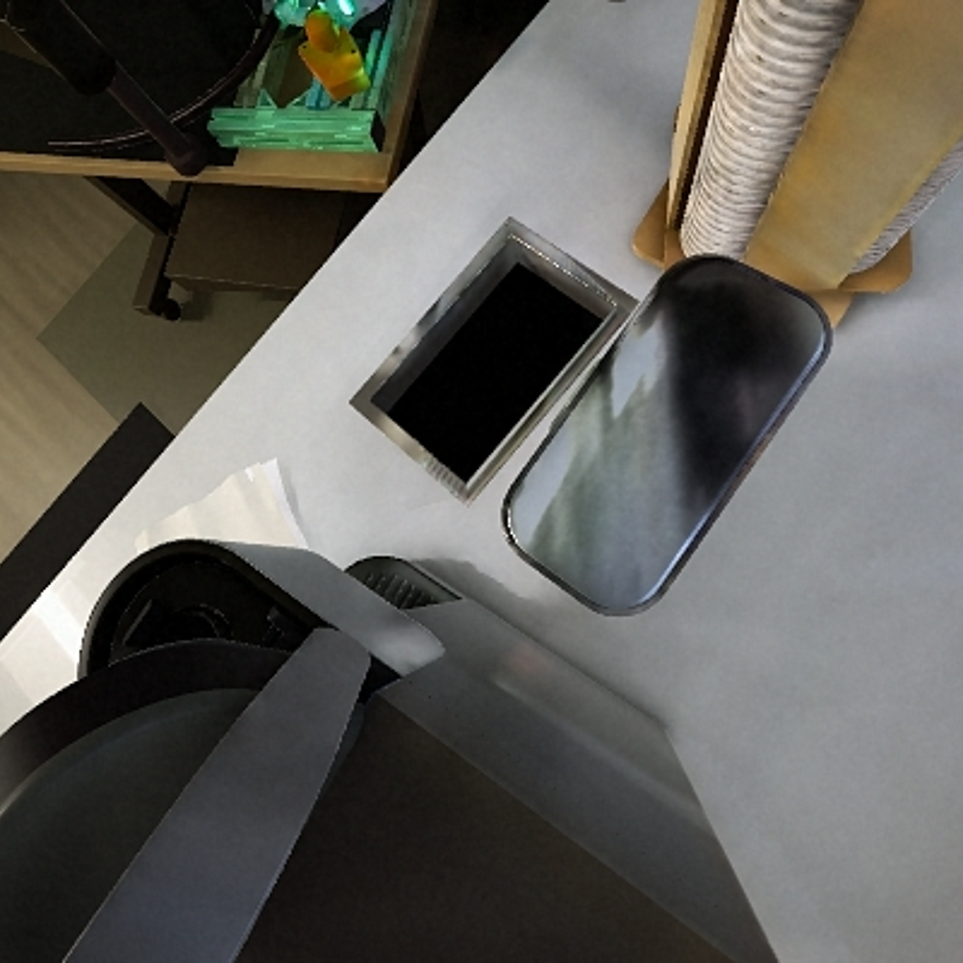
The steel container @ <603, 475>: how wide? Spell it out.
one hundred twelve millimetres
Can you estimate how long the steel container @ <603, 475> is? Spell it out.
two hundred thirty-two millimetres
How far is the steel container @ <603, 475> from me, looking through this camera? Spell it out.
three hundred twenty-two millimetres
